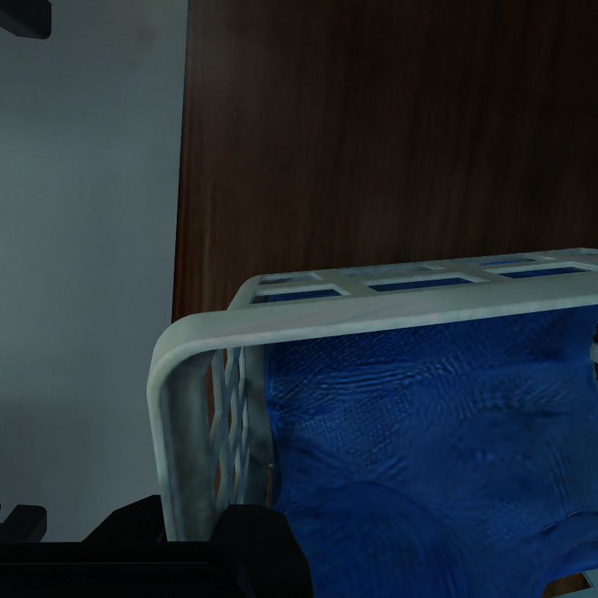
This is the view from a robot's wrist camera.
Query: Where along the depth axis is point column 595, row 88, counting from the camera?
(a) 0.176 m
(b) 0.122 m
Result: a
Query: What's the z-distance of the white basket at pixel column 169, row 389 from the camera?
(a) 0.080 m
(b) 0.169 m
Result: a
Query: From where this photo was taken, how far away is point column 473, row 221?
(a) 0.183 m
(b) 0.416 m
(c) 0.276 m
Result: a
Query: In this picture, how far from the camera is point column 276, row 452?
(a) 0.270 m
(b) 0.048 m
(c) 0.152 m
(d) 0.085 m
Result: c
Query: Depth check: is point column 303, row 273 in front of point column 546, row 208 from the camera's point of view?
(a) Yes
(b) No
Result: a
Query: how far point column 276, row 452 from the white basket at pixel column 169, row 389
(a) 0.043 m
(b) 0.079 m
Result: b
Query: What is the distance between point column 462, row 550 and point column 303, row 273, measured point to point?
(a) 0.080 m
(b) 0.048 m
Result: a
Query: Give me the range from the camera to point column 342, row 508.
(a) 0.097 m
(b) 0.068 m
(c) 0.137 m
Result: c
